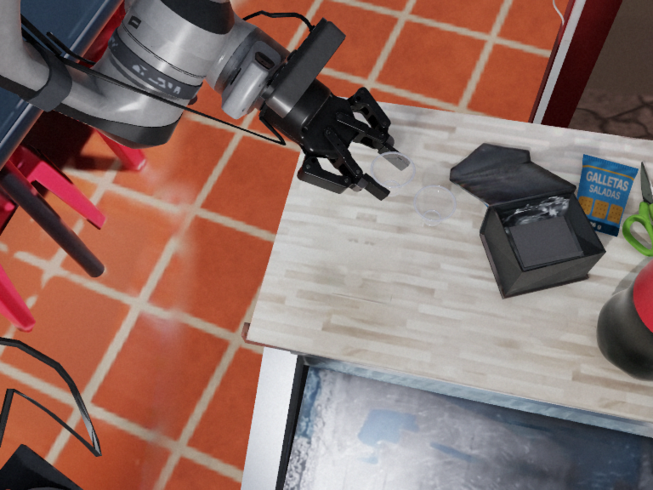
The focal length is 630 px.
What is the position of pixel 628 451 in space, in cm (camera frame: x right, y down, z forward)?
(37.6, 25.6, 78.0)

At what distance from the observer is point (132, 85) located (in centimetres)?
61.3

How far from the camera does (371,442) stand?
31.94 inches

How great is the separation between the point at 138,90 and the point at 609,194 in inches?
23.12

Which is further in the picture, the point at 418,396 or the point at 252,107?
the point at 418,396

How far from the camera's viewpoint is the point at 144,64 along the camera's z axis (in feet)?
1.976

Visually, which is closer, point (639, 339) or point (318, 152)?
point (639, 339)

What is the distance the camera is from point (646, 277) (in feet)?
1.928

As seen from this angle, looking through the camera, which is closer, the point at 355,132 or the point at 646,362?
the point at 646,362

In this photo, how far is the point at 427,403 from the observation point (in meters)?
0.816

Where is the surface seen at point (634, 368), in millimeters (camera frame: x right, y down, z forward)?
(327, 131, 667)

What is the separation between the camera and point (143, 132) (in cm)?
64.0

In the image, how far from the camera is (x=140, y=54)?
1.972 ft

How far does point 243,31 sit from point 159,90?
13.2cm

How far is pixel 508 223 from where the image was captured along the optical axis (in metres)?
0.759

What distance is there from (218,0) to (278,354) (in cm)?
42.9

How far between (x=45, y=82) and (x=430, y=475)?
0.626m

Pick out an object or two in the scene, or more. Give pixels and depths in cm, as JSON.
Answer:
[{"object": "clear plastic cup", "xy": [404, 173], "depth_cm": 75.7}, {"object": "blue cracker packet", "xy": [600, 200], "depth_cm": 80.3}, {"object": "green handled scissors", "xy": [644, 213], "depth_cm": 79.2}, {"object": "black box", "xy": [496, 180], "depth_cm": 79.9}]
